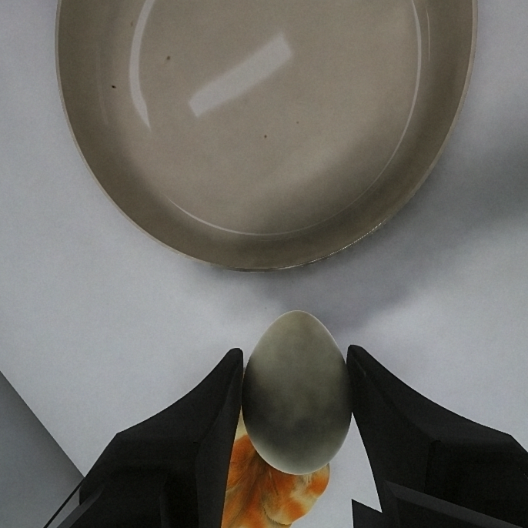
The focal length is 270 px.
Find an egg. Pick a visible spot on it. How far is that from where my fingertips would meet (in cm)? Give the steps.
Where the fingertips would meet: pixel (294, 369), depth ~ 12.7 cm
Egg: pixel (297, 438), depth ~ 9.3 cm
Ahead = object depth - fingertip depth = 9.3 - 12.7 = -3.4 cm
Right of the fingertips ~ -0.1 cm
Down from the fingertips ~ 0.6 cm
Straight-line distance = sqrt(ahead**2 + right**2 + down**2) = sqrt((-3.4)**2 + (-0.1)**2 + 0.6**2) = 3.5 cm
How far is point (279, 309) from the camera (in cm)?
18.8
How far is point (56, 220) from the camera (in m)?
0.202
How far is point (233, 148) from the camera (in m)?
0.168
